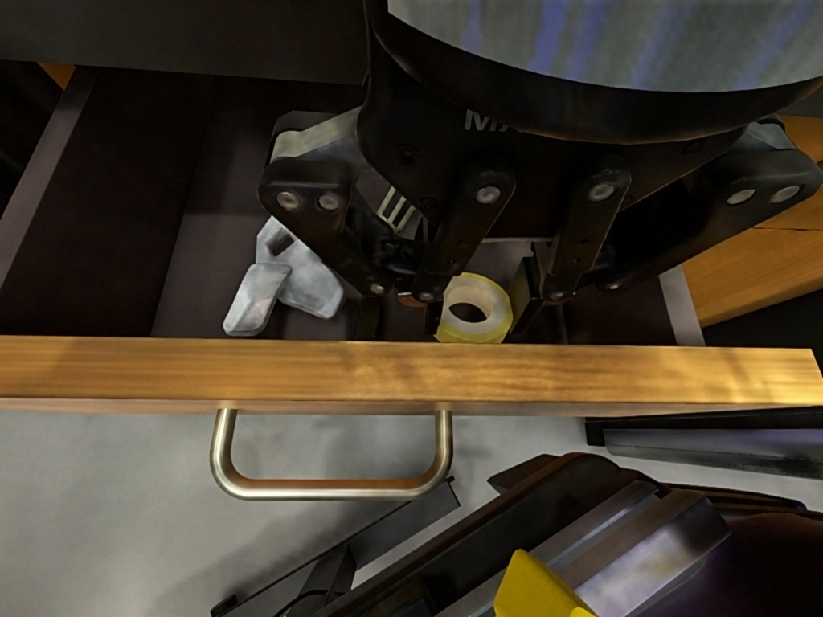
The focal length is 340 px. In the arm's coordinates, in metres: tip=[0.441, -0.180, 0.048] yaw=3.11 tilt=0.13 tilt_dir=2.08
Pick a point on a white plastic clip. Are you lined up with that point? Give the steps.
White plastic clip: pixel (320, 298)
Where the gripper would land: (456, 335)
Gap right in the picture ≈ -0.085 m
Gap up in the picture ≈ 0.020 m
Picture right, in the arm's axes = (cos(yaw), sin(yaw)) = (cos(3.11), sin(3.11)) = (-1.000, 0.032)
Picture up, in the arm's axes = (-sin(yaw), cos(yaw)) = (-0.032, -1.000)
Move = gap right · picture right + gap up · picture up = -0.085 · (-1.000, 0.032) + 0.020 · (-0.032, -1.000) = (0.084, -0.023) m
Goal = tip + move = (0.441, -0.180) + (0.084, -0.023) = (0.525, -0.203) m
Length of the move = √(0.084² + (-0.023)²) = 0.087 m
Lined up (within 0.02 m)? 0.087 ≥ 0.02, so no
